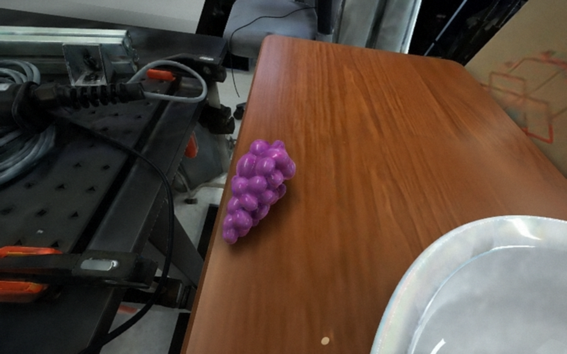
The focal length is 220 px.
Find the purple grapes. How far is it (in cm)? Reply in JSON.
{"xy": [273, 161], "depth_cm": 14.4}
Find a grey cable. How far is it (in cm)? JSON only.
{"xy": [198, 99], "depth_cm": 26.6}
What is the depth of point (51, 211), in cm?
17.9
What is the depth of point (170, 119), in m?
0.276
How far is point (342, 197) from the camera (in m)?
0.182
